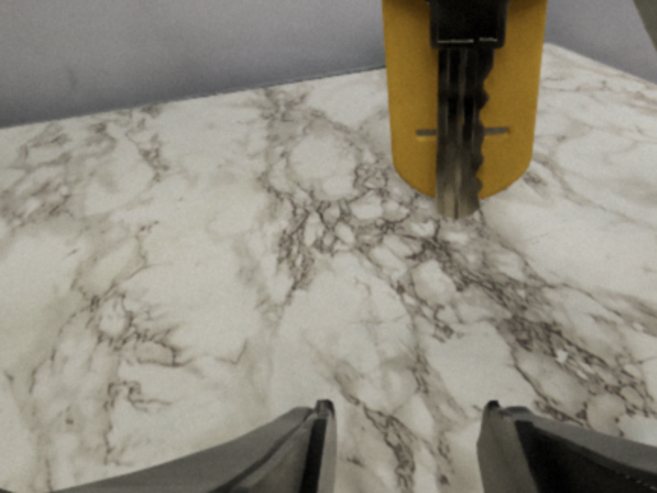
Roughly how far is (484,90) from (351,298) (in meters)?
0.237

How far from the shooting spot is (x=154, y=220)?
0.399 m

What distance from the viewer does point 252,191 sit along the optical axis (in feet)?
1.384

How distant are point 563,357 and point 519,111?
0.689 feet

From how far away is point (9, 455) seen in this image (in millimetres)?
244

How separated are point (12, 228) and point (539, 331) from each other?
0.356m

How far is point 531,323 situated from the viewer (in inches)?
10.90

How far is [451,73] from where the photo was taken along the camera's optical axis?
76mm

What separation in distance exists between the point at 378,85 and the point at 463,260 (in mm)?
323

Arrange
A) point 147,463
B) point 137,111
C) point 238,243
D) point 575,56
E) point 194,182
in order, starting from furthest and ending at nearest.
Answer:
1. point 575,56
2. point 137,111
3. point 194,182
4. point 238,243
5. point 147,463

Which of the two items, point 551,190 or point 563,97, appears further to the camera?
point 563,97

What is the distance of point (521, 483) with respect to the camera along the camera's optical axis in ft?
0.261

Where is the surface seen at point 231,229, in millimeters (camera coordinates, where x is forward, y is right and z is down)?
(380, -64, -11)

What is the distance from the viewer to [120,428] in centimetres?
25.0

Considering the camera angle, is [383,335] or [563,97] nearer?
[383,335]

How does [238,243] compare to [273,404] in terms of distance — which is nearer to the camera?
[273,404]

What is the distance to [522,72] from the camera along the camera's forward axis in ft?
0.247

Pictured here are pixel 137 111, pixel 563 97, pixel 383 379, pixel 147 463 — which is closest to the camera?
pixel 147 463

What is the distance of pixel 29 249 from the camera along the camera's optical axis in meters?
0.382

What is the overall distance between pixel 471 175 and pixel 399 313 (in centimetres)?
21.6

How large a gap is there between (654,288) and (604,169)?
14.4 centimetres

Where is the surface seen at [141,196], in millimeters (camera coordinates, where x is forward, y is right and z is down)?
(431, -138, -37)

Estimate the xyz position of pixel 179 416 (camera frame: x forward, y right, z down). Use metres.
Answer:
(0.252, -0.066, 0.076)
